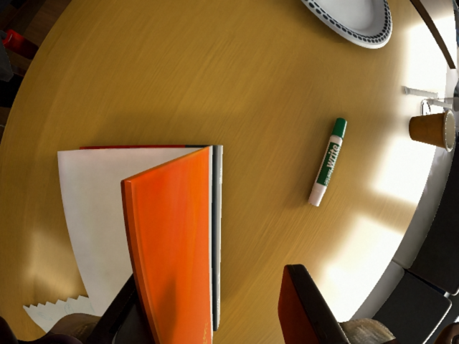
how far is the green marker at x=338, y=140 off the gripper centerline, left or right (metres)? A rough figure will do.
right: 0.15 metres

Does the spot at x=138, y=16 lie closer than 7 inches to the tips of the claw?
no

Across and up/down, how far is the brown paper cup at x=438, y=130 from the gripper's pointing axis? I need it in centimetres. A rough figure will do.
right: 37 centimetres / up: 9 centimetres

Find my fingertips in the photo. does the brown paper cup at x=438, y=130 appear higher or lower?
higher

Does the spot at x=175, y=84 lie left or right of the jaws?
left

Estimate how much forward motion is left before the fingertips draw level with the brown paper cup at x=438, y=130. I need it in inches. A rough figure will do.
~7 inches

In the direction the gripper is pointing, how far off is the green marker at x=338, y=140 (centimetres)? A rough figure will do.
~20 centimetres

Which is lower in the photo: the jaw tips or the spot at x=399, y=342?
the spot at x=399, y=342

